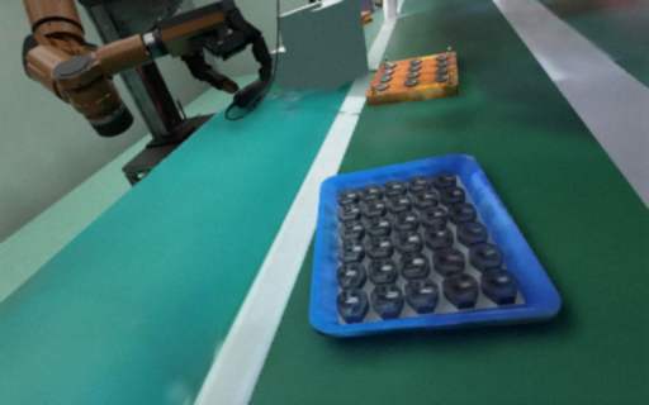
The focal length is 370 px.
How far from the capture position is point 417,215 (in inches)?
13.74

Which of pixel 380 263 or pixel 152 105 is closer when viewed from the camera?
pixel 380 263

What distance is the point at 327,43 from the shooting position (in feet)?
2.34

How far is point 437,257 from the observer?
300mm

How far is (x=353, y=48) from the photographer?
0.77 m

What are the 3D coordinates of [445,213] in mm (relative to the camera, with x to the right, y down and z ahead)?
(113, 10, 343)

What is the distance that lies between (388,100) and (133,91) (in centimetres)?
143.7

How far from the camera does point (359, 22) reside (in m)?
0.76

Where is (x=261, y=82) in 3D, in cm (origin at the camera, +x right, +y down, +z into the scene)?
(-14.4, -27.5, 84.8)

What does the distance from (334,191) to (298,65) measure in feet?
1.52

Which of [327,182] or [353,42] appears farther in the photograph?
[353,42]

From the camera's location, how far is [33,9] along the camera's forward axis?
33.31 inches

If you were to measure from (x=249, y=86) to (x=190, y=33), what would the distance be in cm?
17.0

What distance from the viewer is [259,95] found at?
83.3 centimetres

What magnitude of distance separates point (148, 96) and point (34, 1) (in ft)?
2.54

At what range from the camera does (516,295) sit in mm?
262

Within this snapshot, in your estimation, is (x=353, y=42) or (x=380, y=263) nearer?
(x=380, y=263)
